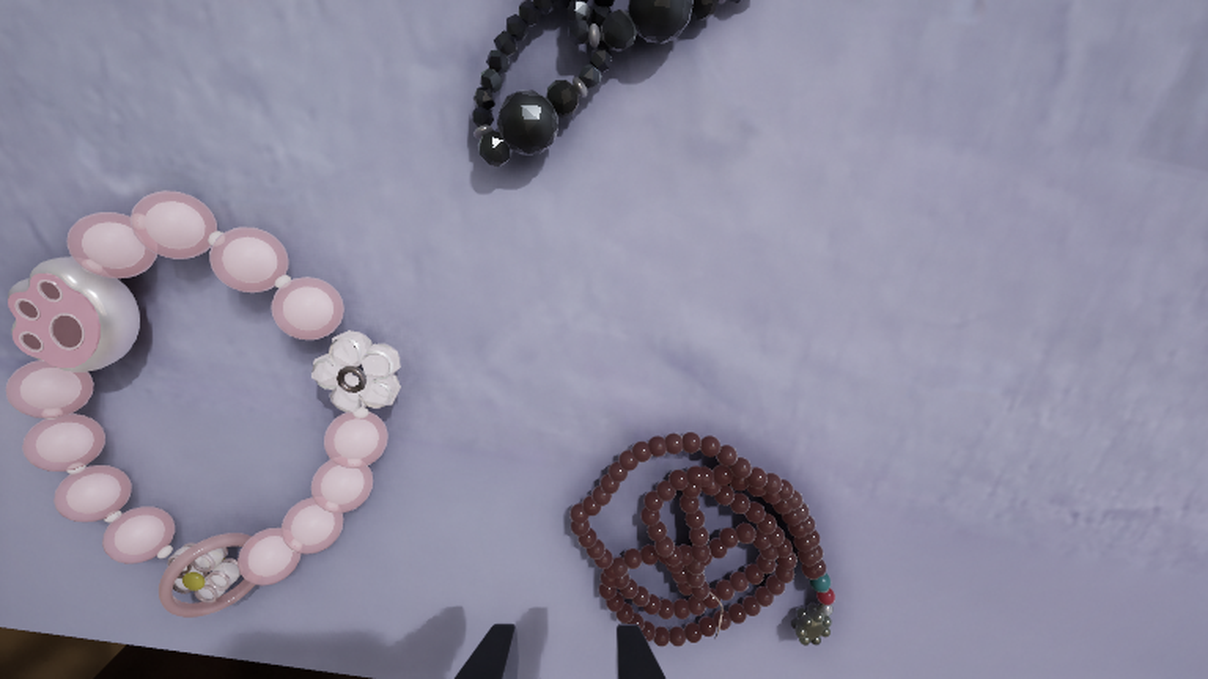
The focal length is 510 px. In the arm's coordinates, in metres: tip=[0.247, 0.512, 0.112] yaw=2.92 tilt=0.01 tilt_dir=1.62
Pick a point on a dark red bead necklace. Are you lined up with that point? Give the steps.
Dark red bead necklace: at (784, 494)
Spot straight below the gripper: (575, 532)
Offset right in the picture ≈ 0.049 m
Offset up in the picture ≈ 0.011 m
Picture right, in the arm's axes = (cos(yaw), sin(yaw)) = (cos(2.92), sin(2.92)) = (-0.976, 0.220)
Picture up, in the arm's axes = (-sin(yaw), cos(yaw)) = (-0.220, -0.976)
Move = offset right × picture right + offset up × picture up = 0.049 × (-0.976, 0.220) + 0.011 × (-0.220, -0.976) = (-0.050, 0.000) m
Target = tip + move = (0.247, 0.512) + (-0.050, 0.000) = (0.197, 0.512) m
Length of the move = √((-0.050)² + 0.000²) = 0.050 m
Lined up (within 0.02 m)? 0.050 ≥ 0.02, so no
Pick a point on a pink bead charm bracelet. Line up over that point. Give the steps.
Pink bead charm bracelet: at (103, 315)
Spot straight below the gripper: (575, 532)
Offset right in the picture ≈ -0.090 m
Offset up in the picture ≈ 0.057 m
Picture right, in the arm's axes = (cos(yaw), sin(yaw)) = (cos(2.92), sin(2.92)) = (-0.976, 0.220)
Picture up, in the arm's axes = (-sin(yaw), cos(yaw)) = (-0.220, -0.976)
Move = offset right × picture right + offset up × picture up = -0.090 × (-0.976, 0.220) + 0.057 × (-0.220, -0.976) = (0.075, -0.075) m
Target = tip + move = (0.247, 0.512) + (0.075, -0.075) = (0.322, 0.437) m
Length of the move = √(0.075² + (-0.075)²) = 0.106 m
Already lined up (within 0.02 m)? 0.106 ≥ 0.02, so no
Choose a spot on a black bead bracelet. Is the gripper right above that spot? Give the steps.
Black bead bracelet: at (530, 134)
Spot straight below the gripper: (575, 532)
Offset right in the picture ≈ -0.006 m
Offset up in the picture ≈ 0.089 m
Picture right, in the arm's axes = (cos(yaw), sin(yaw)) = (cos(2.92), sin(2.92)) = (-0.976, 0.220)
Picture up, in the arm's axes = (-sin(yaw), cos(yaw)) = (-0.220, -0.976)
Move = offset right × picture right + offset up × picture up = -0.006 × (-0.976, 0.220) + 0.089 × (-0.220, -0.976) = (-0.014, -0.088) m
Target = tip + move = (0.247, 0.512) + (-0.014, -0.088) = (0.233, 0.424) m
Length of the move = √((-0.014)² + (-0.088)²) = 0.089 m
Lined up (within 0.02 m)? 0.089 ≥ 0.02, so no
